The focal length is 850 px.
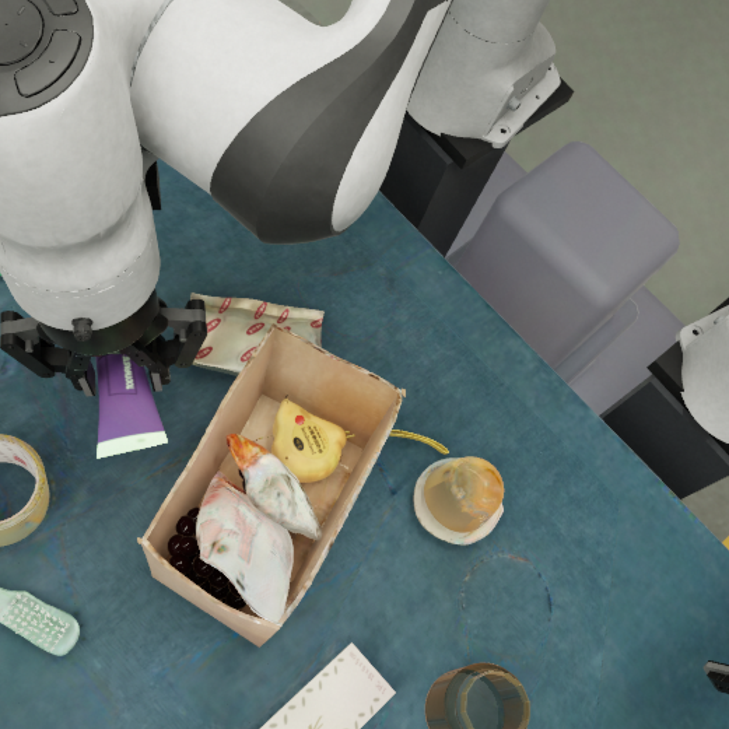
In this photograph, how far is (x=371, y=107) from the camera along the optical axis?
396 millimetres

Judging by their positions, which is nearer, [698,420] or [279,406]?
[279,406]

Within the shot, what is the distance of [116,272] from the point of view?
17.42 inches

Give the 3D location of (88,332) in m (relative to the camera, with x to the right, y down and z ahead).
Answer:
(-0.152, -0.017, 0.466)

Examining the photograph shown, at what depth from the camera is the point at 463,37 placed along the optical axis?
972 mm

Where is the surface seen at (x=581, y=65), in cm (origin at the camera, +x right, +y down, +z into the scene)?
(55.9, -77.1, 229.8)

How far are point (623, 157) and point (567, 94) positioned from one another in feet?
3.692

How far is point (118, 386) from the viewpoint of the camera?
0.633 m

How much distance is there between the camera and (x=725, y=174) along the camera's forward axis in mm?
2245

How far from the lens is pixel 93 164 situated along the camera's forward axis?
370mm

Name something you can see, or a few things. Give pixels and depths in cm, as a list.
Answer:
- jelly cup (463, 511): 81.8 cm
- yellow tape measure (298, 447): 82.4 cm
- light green brush (59, 637): 73.3 cm
- jar (494, 708): 80.7 cm

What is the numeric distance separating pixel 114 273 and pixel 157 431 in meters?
0.204

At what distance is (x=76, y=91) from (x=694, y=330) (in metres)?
0.858

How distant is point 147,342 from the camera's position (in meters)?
0.574

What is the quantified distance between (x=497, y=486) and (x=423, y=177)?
18.57 inches

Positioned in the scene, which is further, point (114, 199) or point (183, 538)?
point (183, 538)

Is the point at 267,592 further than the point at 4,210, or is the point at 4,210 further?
the point at 267,592

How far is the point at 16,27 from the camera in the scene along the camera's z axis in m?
0.341
